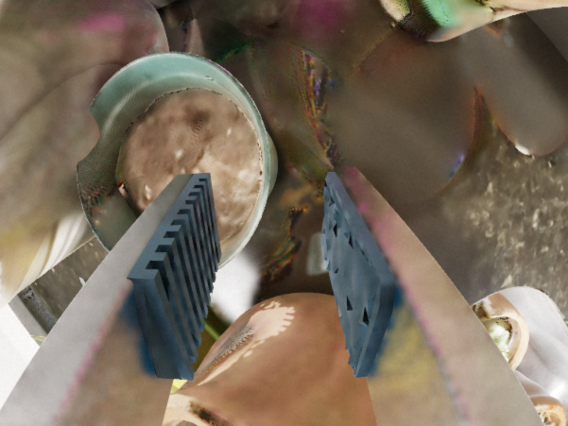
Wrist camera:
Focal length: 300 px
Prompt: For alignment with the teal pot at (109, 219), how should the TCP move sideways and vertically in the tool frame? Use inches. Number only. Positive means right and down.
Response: (-3, 1)

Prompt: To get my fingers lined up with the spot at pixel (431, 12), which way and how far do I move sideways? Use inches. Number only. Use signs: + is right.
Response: 3

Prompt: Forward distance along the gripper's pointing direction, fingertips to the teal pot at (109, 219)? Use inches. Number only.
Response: 2

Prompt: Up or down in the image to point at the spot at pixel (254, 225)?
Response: down

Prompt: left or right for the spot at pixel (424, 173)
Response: right

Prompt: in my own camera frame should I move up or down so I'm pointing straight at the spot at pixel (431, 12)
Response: up

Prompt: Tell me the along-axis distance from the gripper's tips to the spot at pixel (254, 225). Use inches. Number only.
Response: 1

